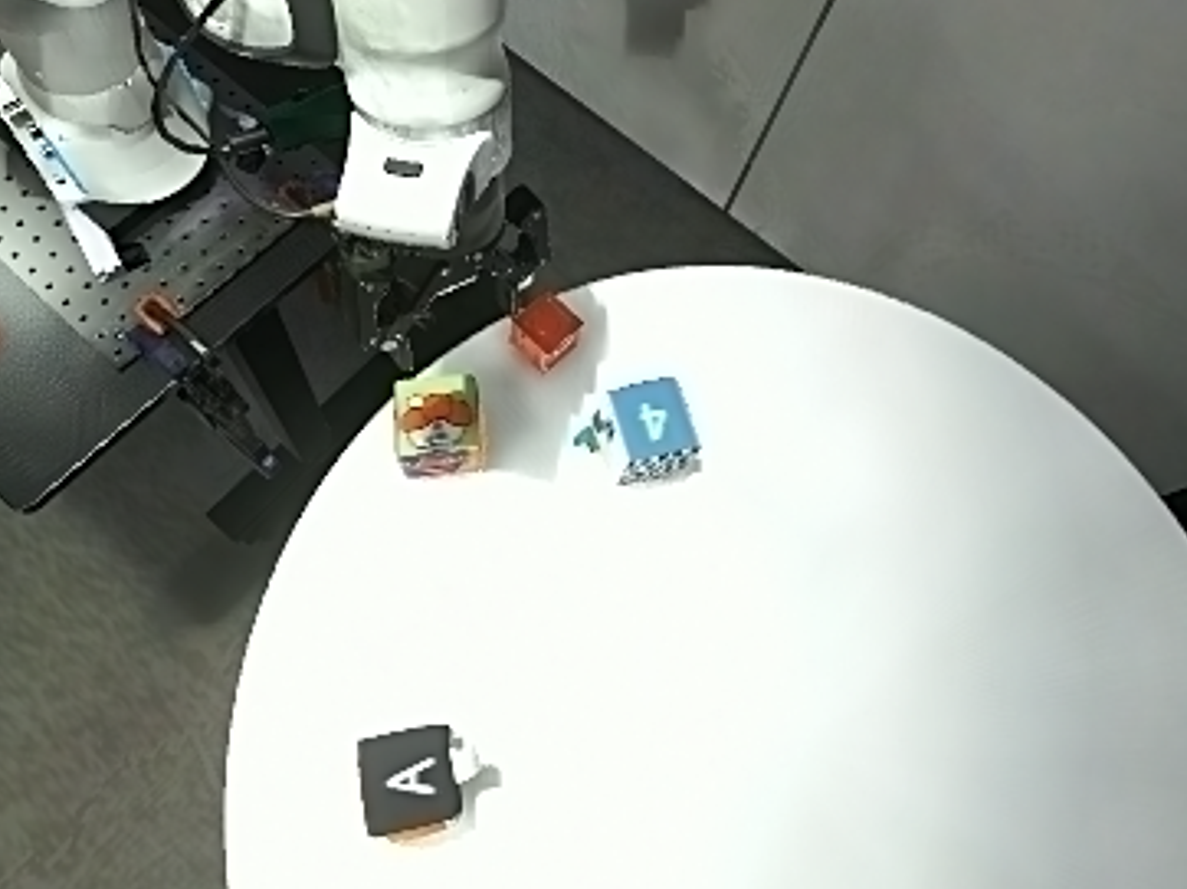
Of the cube toy near 401,805 and the small red-orange cube toy near 562,329, the one farther from the camera is the small red-orange cube toy.
The span of the cube toy near 401,805 from edge to edge is nine centimetres.
